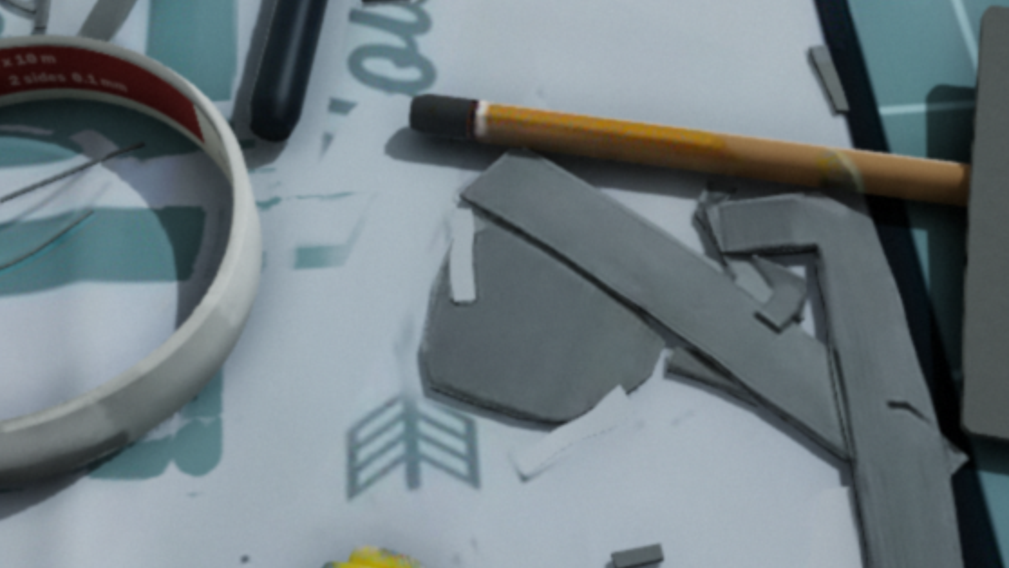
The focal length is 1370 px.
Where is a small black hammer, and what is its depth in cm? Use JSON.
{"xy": [288, 93], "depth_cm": 26.8}
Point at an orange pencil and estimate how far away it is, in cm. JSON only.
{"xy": [863, 176], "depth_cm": 26.0}
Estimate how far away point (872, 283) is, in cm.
25.3
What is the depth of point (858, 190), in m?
0.263
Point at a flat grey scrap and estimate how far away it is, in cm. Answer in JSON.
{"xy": [590, 337], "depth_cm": 24.8}
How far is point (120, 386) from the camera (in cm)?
22.7
